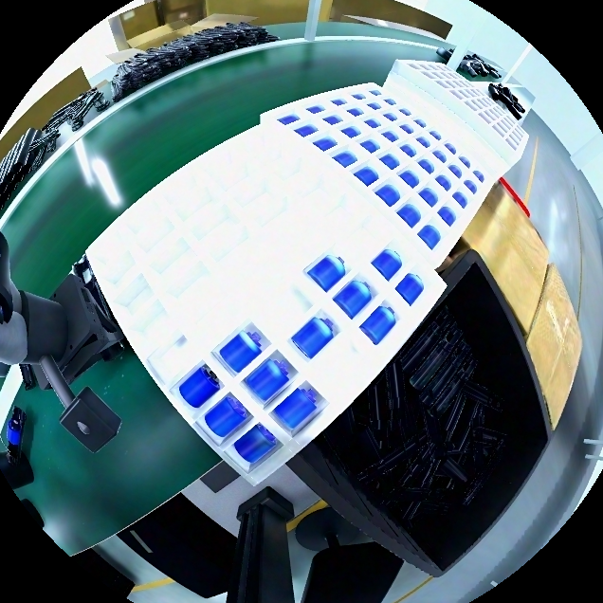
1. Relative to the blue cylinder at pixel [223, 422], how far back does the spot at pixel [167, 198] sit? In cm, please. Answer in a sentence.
The spot at pixel [167, 198] is farther from the camera than the blue cylinder at pixel [223, 422] by 6.3cm.
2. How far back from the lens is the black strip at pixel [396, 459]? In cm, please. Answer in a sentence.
The black strip at pixel [396, 459] has a depth from the camera of 35.4cm.
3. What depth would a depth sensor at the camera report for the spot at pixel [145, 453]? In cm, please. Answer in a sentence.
The camera is separated from the spot at pixel [145, 453] by 20.6cm.
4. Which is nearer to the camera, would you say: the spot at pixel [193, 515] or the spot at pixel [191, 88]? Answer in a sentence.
Checking the spot at pixel [193, 515] against the spot at pixel [191, 88], the one with less depth is the spot at pixel [191, 88].
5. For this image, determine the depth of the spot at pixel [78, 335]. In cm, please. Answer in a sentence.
The z-distance from the camera to the spot at pixel [78, 335] is 13.1cm.
